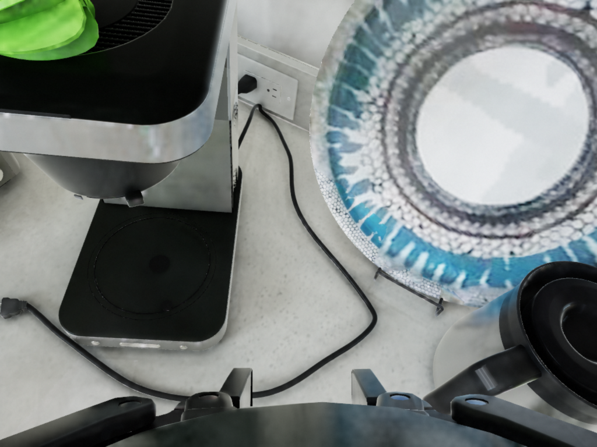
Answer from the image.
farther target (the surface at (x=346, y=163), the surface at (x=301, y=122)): The surface at (x=301, y=122).
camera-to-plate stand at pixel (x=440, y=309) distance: 19.7 inches.
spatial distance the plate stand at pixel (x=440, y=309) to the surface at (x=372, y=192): 6.5 inches.
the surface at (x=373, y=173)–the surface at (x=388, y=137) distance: 1.9 inches.
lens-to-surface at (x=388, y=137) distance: 19.8 inches.
